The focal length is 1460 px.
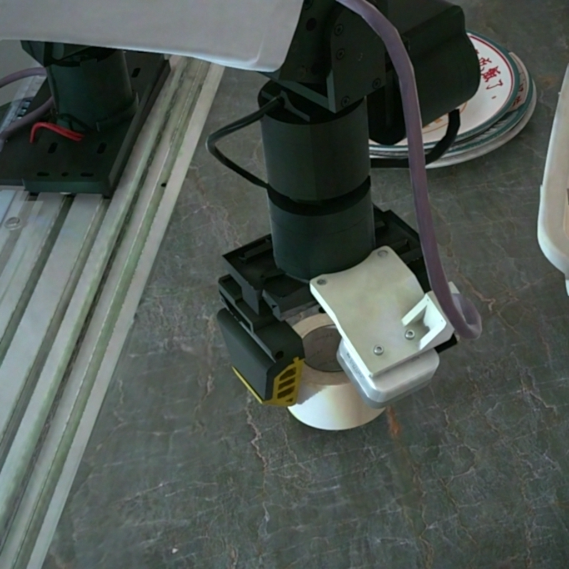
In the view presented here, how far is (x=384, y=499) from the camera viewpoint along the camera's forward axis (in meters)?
0.84

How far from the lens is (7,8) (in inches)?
22.39

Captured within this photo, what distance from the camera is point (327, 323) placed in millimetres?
889

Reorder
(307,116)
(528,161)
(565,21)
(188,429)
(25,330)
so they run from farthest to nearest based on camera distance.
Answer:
(565,21), (528,161), (25,330), (188,429), (307,116)

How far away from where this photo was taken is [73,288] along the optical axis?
1.04 m

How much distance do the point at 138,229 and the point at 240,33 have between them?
0.45 metres

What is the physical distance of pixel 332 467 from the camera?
0.87 m

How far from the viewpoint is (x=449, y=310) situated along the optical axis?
24.39 inches

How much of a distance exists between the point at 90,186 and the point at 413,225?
0.25m

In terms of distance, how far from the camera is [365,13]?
0.64 meters

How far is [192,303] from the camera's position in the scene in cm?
99.6

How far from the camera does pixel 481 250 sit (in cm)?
100.6

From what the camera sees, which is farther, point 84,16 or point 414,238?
point 414,238

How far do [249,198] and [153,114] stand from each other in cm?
15.4

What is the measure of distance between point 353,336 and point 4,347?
1.074 feet

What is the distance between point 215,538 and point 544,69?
529mm

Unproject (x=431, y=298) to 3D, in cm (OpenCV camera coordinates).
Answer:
(7.6, 0.7, 75.6)

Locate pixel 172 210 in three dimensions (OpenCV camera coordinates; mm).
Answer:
(-83, -55, 1081)

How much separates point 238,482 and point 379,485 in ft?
0.28

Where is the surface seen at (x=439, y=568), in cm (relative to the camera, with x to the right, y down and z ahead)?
(8.5, 15.6, 80.0)

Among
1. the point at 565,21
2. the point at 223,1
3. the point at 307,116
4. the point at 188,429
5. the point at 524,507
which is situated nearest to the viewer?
the point at 223,1

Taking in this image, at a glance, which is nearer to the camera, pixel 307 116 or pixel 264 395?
pixel 307 116

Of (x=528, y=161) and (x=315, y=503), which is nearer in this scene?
(x=315, y=503)
